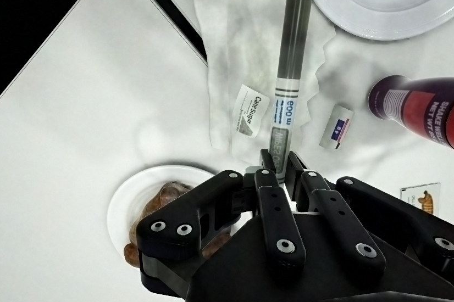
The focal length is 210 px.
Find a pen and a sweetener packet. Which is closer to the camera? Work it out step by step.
Pen: pixel (283, 139), depth ≈ 14.7 cm
Sweetener packet: pixel (250, 115), depth ≈ 23.2 cm
Depths: 14.7 < 23.2
Answer: pen
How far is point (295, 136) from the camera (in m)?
0.24
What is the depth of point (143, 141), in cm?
25.1
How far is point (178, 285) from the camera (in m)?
0.07
